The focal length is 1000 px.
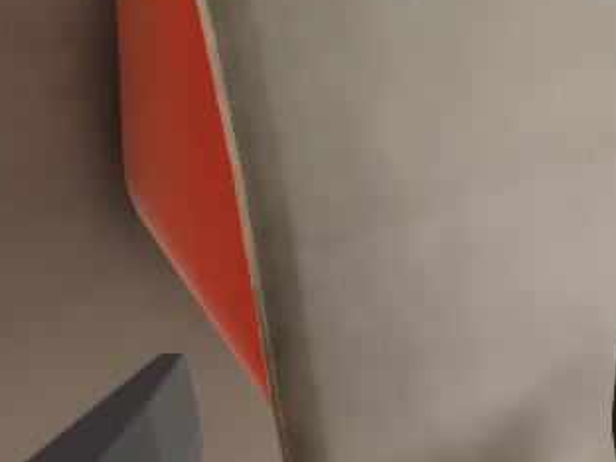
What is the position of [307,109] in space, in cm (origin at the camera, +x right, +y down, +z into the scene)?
(0.0, -1.1, 9.5)

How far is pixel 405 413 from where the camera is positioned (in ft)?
0.367

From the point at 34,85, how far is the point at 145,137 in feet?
0.066

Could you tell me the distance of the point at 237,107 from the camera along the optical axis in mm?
94

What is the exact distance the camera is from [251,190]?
98mm

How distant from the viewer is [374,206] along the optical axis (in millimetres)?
101

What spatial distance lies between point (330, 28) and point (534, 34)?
0.022 meters

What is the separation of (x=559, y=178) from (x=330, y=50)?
3.1 cm

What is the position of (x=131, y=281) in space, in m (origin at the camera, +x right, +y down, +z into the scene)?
(-0.035, 0.010, 0.203)

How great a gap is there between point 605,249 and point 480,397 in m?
0.022

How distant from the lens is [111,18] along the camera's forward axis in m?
0.168

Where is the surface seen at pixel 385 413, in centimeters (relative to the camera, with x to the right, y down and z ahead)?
(0.9, 2.0, 11.1)

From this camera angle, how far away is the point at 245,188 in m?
0.098

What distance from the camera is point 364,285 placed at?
0.342 ft

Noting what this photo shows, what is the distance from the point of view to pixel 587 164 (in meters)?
0.108

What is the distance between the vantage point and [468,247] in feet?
0.349
